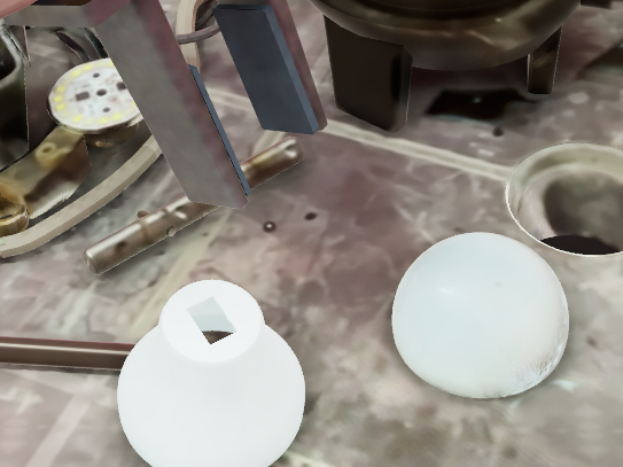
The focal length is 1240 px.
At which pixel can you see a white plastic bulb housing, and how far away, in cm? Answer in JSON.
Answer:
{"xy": [170, 396], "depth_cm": 35.9}

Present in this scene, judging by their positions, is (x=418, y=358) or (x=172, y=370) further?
(x=418, y=358)

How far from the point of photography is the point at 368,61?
0.461 metres

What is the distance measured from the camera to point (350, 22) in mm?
446

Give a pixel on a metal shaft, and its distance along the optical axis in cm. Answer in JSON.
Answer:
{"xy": [156, 220], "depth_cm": 44.0}

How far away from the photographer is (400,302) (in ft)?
1.312

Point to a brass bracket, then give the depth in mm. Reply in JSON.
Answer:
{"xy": [70, 165], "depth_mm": 459}

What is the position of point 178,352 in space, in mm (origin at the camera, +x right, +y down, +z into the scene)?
(-37, 33, 348)

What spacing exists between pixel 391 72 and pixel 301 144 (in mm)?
43

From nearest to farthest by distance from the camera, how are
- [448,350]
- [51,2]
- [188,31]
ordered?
[51,2] → [448,350] → [188,31]

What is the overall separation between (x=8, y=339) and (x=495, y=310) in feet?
0.520

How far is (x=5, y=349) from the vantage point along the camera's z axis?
0.406 metres

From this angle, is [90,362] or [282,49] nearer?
[282,49]

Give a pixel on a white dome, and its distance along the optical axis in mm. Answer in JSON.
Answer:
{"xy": [500, 297], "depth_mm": 382}

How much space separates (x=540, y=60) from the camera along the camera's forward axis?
1.568 ft

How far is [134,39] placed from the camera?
1.056ft

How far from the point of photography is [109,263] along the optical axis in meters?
0.433

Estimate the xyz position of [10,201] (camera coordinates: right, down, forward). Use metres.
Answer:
(-0.110, -0.012, 0.455)

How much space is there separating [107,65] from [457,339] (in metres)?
0.192

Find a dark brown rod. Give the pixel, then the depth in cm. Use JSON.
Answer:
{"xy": [10, 347], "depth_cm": 40.6}

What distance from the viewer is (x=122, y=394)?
1.243 feet

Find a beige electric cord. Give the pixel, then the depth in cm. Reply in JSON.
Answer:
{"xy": [47, 225], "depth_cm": 44.5}
